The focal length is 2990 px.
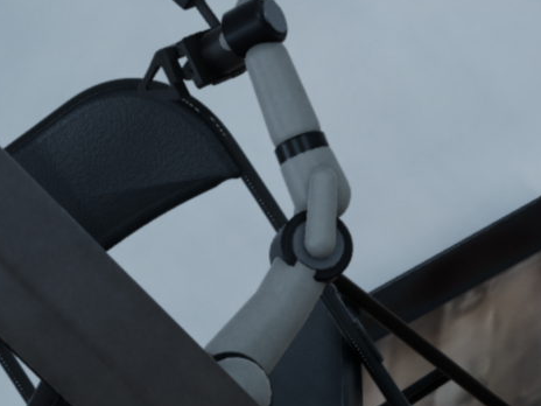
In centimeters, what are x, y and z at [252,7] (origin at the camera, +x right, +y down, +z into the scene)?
(-2.2, -23.3, 357.2)

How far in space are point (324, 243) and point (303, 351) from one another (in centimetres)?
39.7

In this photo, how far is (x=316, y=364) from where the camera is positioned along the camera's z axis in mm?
3809

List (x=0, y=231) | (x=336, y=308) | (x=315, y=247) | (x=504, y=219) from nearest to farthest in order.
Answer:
(x=0, y=231) → (x=315, y=247) → (x=336, y=308) → (x=504, y=219)

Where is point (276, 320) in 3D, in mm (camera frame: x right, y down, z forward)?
(7, 136, 3473)

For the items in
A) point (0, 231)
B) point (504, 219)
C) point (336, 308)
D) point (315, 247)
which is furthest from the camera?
point (504, 219)

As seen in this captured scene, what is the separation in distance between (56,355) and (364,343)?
2.845ft

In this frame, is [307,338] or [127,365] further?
[307,338]

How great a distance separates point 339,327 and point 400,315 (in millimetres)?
758

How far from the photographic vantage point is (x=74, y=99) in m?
3.904

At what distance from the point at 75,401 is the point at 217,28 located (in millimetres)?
787

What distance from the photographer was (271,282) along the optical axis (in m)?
3.498

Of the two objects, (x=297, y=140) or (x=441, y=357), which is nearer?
(x=297, y=140)

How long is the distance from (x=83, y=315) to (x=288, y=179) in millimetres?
618

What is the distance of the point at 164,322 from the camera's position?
3066 mm

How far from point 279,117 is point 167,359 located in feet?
1.894

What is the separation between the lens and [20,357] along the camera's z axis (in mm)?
3063

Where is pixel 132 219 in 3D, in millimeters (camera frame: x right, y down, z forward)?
(-181, 22, 3914)

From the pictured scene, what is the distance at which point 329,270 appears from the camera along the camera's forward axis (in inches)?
138.20

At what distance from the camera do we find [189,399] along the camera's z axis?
120.64 inches

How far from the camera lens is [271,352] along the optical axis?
346.7cm

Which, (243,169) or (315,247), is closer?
(315,247)

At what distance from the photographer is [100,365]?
9.858 ft
